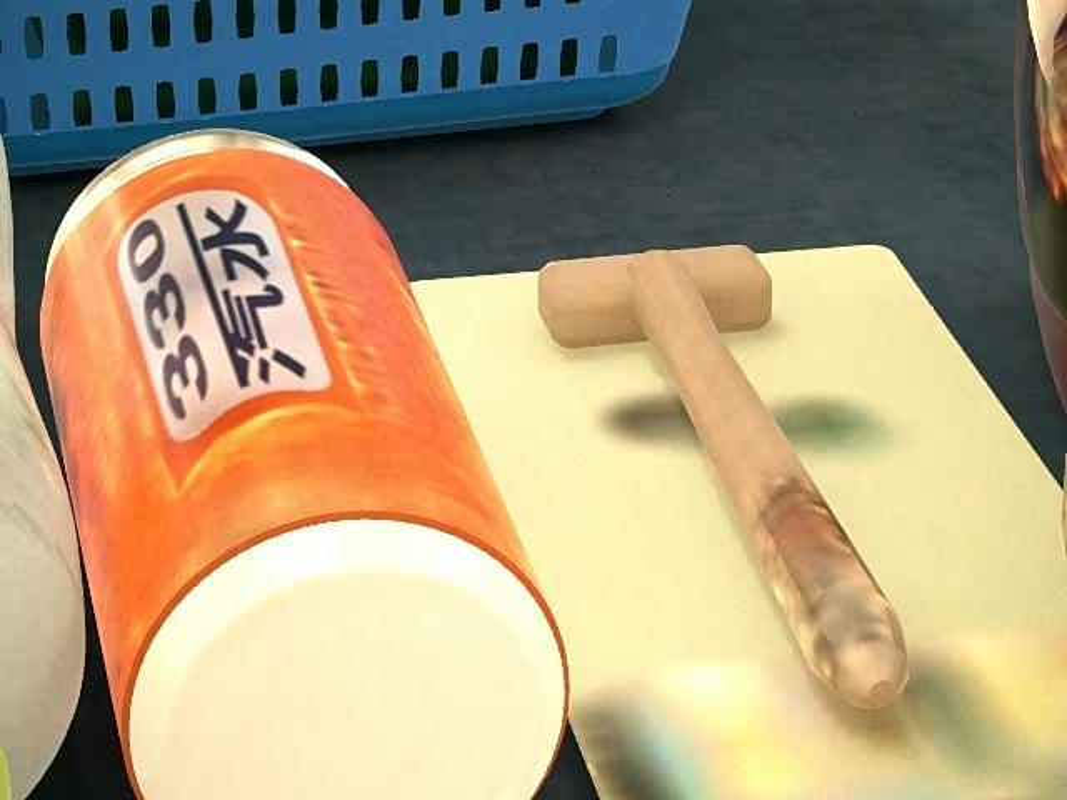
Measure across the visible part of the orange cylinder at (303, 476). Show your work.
True size ≈ 5.4 cm
Endpoints: (76, 522), (477, 441)
Size in pixels = √((477 − 76)² + (522 − 441)²) = 409 px
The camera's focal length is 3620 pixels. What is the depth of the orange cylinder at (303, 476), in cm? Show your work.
Distance = focal length × true size / size in pixels = 3620 × 5.4 / 409 = 47.8 cm
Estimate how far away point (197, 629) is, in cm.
43.1
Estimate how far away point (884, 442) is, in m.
0.571
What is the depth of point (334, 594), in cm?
43.4
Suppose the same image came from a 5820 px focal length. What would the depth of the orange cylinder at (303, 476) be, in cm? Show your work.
Distance = focal length × true size / size in pixels = 5820 × 5.4 / 409 = 76.8 cm
